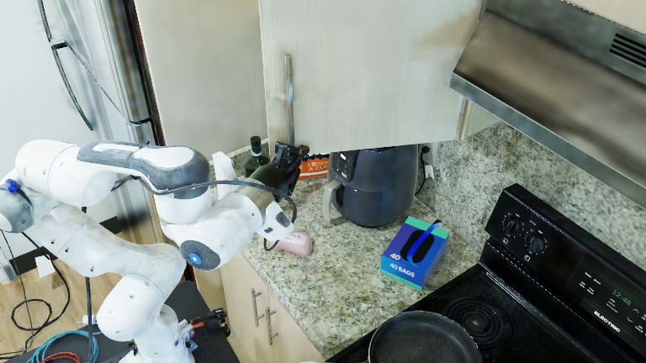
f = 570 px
Question: Range to the air fryer basket at (348,198) in m? Digits only.
Answer: 1.79

Question: How far back from pixel (406,124) is pixel (59,339) along the optical axis in m? Digits only.
Answer: 0.47

Question: i need the depth for pixel (637,126)
I need it in m. Digits only.
Answer: 0.80

Question: What's the distance from my viewpoint to the fridge door at (110,52) in m? Digits only.
Answer: 1.59

Question: From the camera, how far is pixel (57,157) in m? Digits only.
Answer: 1.06

Question: Checking: how far is the fridge door at (110,52) from the air fryer basket at (348,198) in m? Digits only.
Answer: 0.81

Question: what depth is pixel (133,345) at
I need it in m. Digits only.
Answer: 1.44

